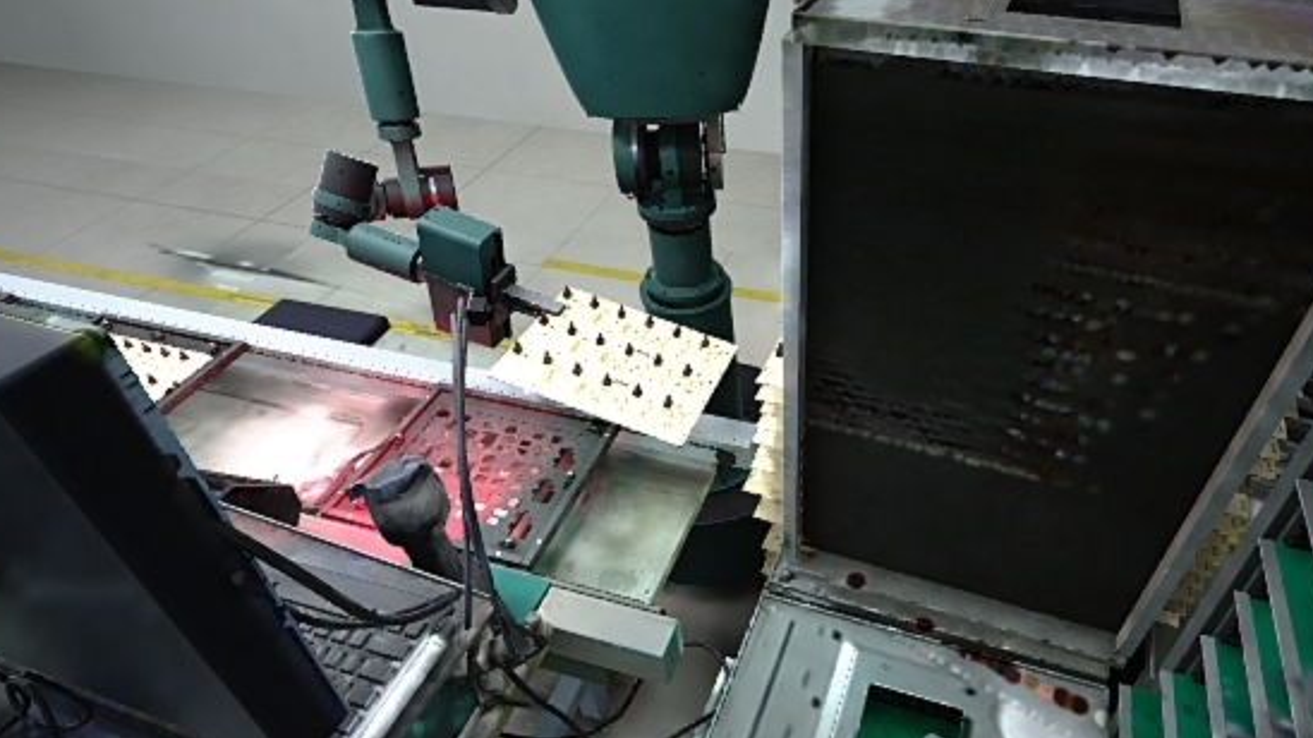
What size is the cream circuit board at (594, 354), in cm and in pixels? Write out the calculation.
Physical size: about 21.2 cm
Endpoints: (527, 330), (708, 396)
Apparent size = sqrt((708 - 527)^2 + (396 - 330)^2) = 193 px
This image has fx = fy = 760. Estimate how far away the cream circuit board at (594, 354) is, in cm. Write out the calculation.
Depth = focal length * physical size / apparent size = 760 * 21.2 / 193 = 83.5 cm
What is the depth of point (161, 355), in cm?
108.0
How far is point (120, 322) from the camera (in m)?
1.133
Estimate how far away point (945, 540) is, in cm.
74.6
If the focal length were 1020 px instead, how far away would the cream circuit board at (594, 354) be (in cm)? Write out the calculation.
Depth = focal length * physical size / apparent size = 1020 * 21.2 / 193 = 112.0 cm
